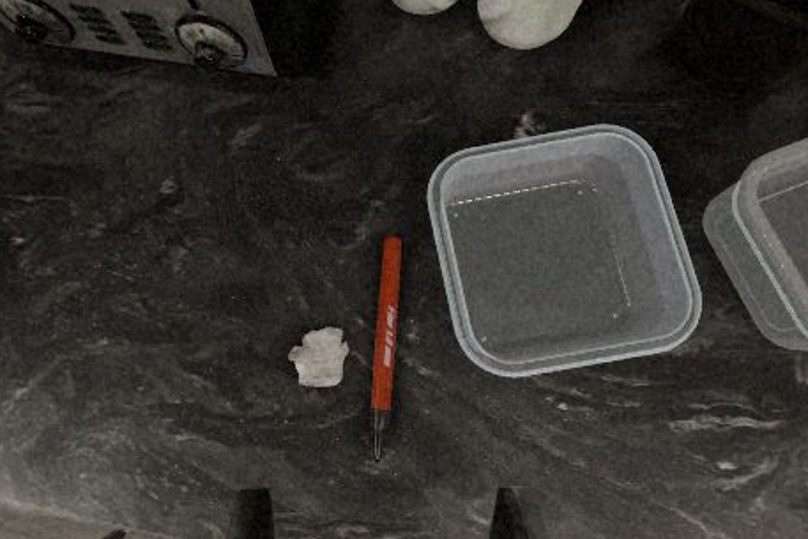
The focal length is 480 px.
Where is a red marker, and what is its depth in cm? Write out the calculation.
Position in the image: (381, 425)
Opposite edges: (376, 462), (392, 237)
Span in the image = √((392 − 376)² + (462 − 237)²) = 226 px
True span ≈ 15.8 cm
Depth = focal length × true span ÷ span in the image = 480 × 15.8 ÷ 226 = 33.6 cm
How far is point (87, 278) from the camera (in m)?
0.371
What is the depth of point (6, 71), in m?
0.412
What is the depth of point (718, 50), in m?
0.339
